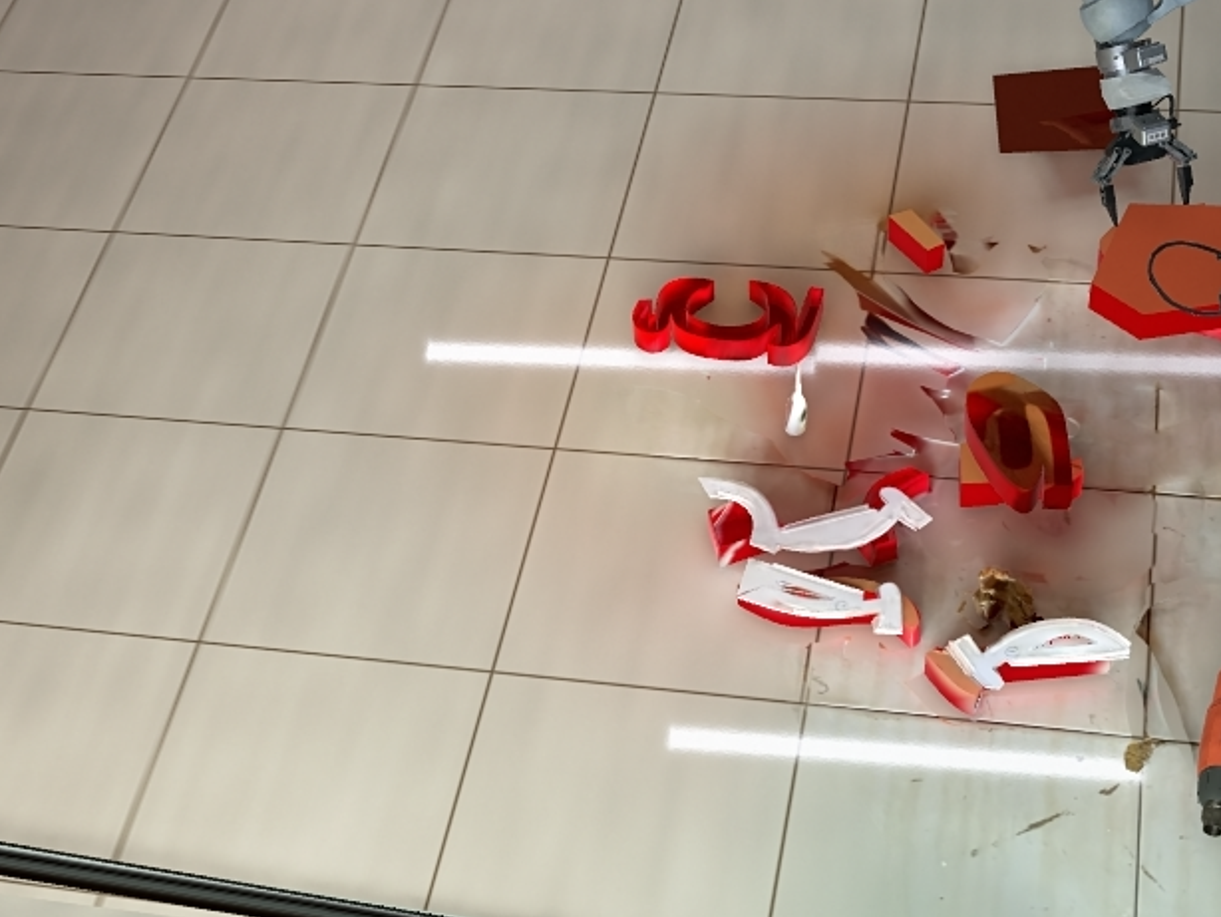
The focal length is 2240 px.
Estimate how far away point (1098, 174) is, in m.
3.135
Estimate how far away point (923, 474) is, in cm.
302.1
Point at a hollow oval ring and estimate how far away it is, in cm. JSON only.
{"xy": [1021, 432], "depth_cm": 297.0}
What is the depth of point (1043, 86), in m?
3.566
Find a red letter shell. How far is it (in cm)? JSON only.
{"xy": [792, 343], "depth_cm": 327.0}
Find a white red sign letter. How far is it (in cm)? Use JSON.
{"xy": [1011, 649], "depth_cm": 279.8}
